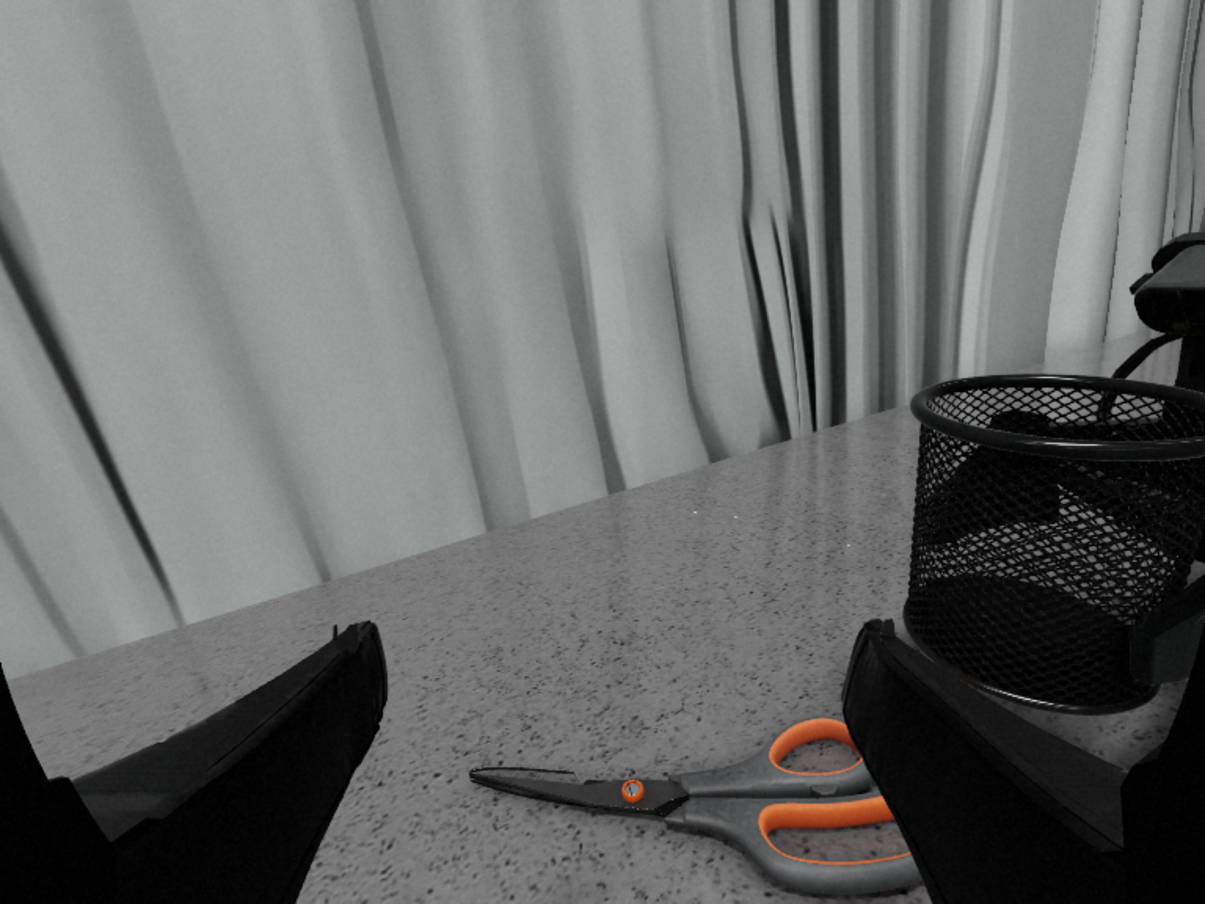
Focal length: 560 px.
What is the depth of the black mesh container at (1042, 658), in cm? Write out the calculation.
Real span ≈ 12.7 cm
Opposite edges: (1048, 710), (1060, 375)
Apparent span = √((1060 − 1048)² + (710 − 375)²) = 335 px
Depth = focal length × real span ÷ apparent span = 560 × 12.7 ÷ 335 = 21.2 cm
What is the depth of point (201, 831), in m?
0.068
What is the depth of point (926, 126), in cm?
76.1
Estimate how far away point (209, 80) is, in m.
0.416
